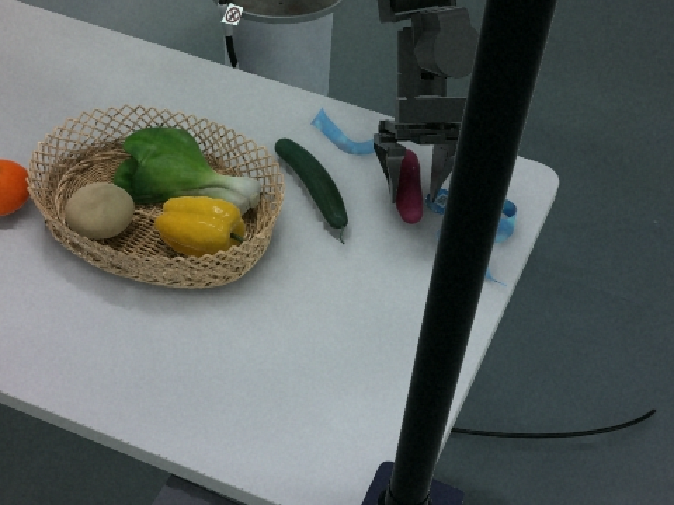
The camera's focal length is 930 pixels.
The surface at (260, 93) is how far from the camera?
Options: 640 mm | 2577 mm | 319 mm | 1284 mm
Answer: 1284 mm
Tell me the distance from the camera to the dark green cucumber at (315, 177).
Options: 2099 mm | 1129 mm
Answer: 1129 mm
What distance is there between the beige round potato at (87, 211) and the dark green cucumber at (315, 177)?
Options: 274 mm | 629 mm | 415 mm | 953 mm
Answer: 274 mm
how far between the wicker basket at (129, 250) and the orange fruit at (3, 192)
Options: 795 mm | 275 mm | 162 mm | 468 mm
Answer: 162 mm
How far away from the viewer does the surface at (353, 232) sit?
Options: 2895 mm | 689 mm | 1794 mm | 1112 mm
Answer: 1112 mm
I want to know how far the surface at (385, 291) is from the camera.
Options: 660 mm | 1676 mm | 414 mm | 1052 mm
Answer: 1052 mm
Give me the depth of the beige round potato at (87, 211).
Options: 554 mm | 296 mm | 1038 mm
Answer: 1038 mm
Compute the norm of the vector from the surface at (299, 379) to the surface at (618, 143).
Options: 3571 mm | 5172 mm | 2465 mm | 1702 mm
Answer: 1702 mm
